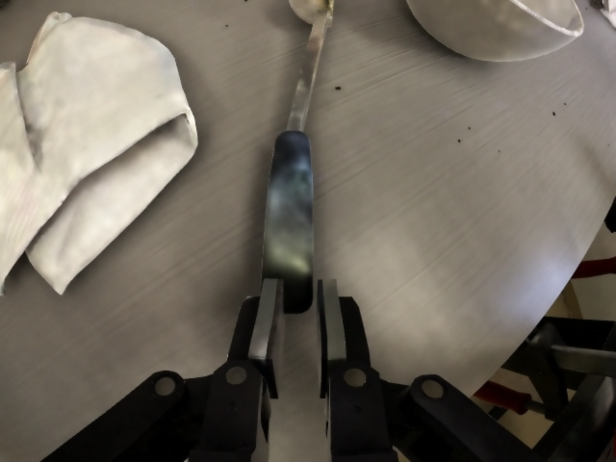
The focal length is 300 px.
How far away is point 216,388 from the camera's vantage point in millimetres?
62

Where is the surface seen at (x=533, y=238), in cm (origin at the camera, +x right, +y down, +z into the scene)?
(14.1, 0.4, 15.2)

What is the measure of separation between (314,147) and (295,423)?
13.4 cm

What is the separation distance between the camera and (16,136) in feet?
0.303

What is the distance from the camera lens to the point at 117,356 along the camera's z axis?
0.386 ft

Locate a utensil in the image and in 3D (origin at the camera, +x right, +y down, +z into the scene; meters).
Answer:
[292,151], at (-0.006, -0.032, 0.118)

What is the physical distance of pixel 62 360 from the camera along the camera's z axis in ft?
0.368

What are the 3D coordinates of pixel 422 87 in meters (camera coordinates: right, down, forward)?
(0.068, -0.086, 0.157)

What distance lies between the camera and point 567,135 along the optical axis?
171 millimetres

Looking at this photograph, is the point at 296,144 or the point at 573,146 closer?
the point at 296,144

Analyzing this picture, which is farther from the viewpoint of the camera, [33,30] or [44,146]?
[33,30]

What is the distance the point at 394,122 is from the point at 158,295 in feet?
0.482

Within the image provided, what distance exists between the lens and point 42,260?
10.3 centimetres

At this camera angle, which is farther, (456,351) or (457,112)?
(457,112)

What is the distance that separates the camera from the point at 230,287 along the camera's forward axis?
0.424 ft

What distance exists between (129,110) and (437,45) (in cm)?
18.9

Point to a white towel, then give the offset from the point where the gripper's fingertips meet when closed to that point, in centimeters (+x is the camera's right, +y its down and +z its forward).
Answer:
[59, 179], offset (-10.2, -4.7, -1.4)

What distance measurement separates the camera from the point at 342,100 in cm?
14.9

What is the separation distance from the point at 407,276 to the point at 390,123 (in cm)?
8.0
